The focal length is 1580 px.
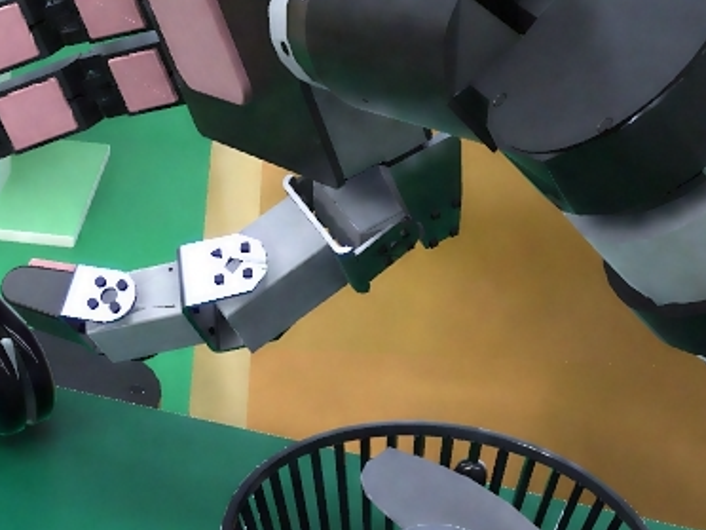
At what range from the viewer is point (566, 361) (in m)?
1.281

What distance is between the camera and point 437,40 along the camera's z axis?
38.3 cm

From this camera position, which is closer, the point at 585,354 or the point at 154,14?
the point at 154,14

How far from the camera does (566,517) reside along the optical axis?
0.560 metres

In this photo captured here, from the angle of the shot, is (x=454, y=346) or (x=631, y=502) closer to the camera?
(x=454, y=346)

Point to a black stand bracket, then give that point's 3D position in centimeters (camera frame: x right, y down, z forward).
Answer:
[14,390], at (-12.8, 4.7, 59.9)

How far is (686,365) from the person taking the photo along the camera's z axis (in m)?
1.293

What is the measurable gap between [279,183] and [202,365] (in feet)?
1.598

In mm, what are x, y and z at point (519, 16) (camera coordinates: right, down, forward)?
(41, -62, 390)

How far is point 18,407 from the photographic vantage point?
602 mm

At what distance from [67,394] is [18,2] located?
16.2cm

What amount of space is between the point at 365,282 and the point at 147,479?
129 millimetres

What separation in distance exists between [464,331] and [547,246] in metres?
0.098

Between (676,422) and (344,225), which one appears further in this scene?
(676,422)

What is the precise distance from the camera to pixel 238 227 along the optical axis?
1343 mm

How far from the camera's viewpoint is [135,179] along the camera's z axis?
2.522 meters

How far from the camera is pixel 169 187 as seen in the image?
2.511 meters

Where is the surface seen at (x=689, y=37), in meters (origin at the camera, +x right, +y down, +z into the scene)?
(0.070, -0.047, 0.327)
